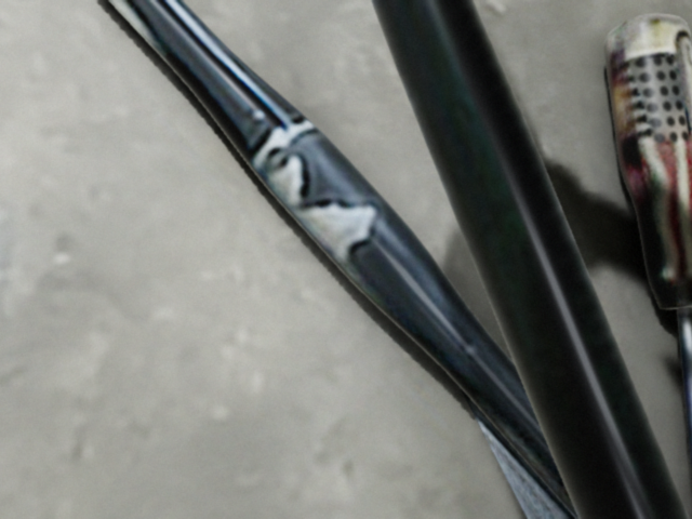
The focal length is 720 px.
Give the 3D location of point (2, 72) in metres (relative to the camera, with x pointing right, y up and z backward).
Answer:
(-0.132, 0.072, -0.275)

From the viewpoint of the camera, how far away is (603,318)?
0.16 meters

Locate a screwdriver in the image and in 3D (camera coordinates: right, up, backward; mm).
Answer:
(678, 190), at (136, 28, -296)

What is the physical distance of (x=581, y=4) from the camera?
342 millimetres

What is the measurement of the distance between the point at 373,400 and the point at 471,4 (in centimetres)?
16.1

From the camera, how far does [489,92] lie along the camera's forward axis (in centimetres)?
15.6

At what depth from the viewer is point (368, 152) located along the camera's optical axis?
300 mm

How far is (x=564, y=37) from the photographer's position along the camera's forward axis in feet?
1.10

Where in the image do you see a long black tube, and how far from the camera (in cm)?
(346,196), 26.1 cm

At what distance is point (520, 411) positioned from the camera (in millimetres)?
262

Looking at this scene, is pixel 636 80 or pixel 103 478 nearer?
pixel 103 478

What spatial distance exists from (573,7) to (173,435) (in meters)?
0.26

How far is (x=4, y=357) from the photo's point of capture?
0.828 feet

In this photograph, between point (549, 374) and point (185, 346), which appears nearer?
point (549, 374)

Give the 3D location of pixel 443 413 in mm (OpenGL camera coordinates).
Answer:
(38, -60, -282)

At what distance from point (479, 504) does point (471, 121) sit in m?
0.17

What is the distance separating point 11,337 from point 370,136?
0.16m

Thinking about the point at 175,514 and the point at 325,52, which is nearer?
the point at 175,514

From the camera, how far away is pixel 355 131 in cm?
30.1
